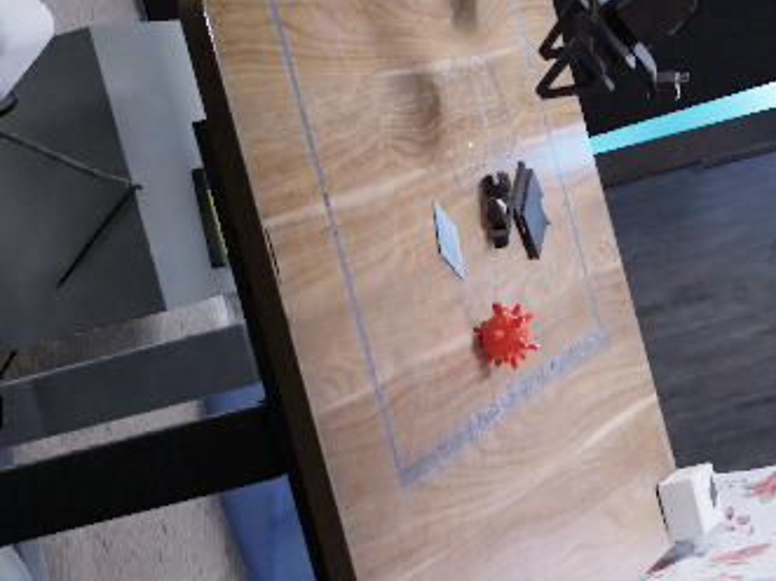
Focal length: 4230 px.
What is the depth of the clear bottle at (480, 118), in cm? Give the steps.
Actual size ≈ 14.4 cm
Endpoints: (456, 58), (504, 177)
Size in the image = √((504 − 456)² + (177 − 58)²) = 128 px
Distance = focal length × actual size ÷ size in the image = 4230 × 14.4 ÷ 128 = 475.9 cm
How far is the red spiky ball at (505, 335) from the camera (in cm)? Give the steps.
Actual size ≈ 7.0 cm
Endpoints: (498, 302), (512, 367)
Size in the image = √((512 − 498)² + (367 − 302)²) = 66 px
Distance = focal length × actual size ÷ size in the image = 4230 × 7.0 ÷ 66 = 448.6 cm
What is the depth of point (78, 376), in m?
5.33
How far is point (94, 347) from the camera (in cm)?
592.1
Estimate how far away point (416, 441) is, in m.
4.08
